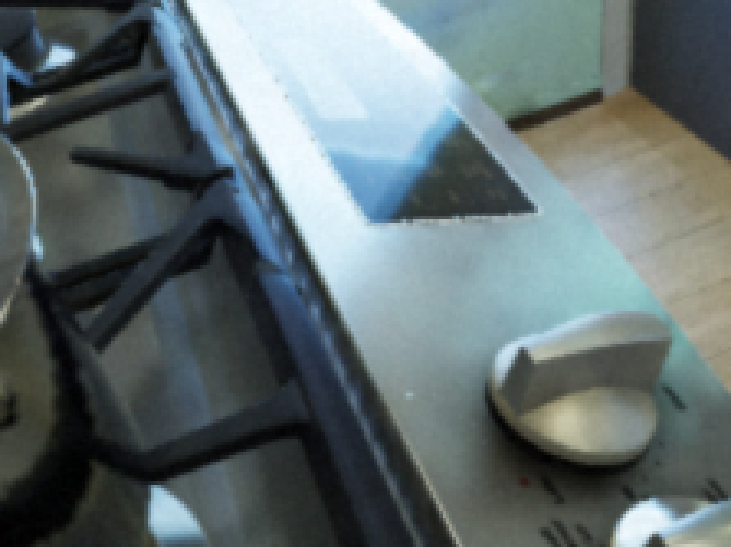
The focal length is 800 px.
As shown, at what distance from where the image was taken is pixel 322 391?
0.250 meters

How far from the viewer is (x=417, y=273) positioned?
0.314 m

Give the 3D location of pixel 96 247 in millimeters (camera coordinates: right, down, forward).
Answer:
(-151, -15, 448)

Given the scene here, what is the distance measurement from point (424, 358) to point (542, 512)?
2.60 inches

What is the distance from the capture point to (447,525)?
0.221 metres

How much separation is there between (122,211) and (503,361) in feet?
0.942

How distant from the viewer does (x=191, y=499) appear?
0.317 metres

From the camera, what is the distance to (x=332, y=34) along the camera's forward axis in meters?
0.508

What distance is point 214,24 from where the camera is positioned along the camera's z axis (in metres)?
0.490

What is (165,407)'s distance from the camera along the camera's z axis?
354 millimetres

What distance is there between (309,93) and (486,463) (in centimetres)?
25.1

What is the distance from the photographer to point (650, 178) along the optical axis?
1736 mm

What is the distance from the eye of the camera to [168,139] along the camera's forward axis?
47.6 centimetres

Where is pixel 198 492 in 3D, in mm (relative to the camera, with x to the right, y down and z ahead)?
(-67, 87, 319)

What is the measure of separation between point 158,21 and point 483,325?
29.6cm

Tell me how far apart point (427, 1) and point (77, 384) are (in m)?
1.606

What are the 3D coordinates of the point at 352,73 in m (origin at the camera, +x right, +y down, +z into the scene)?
(-0.008, -0.115, 0.462)
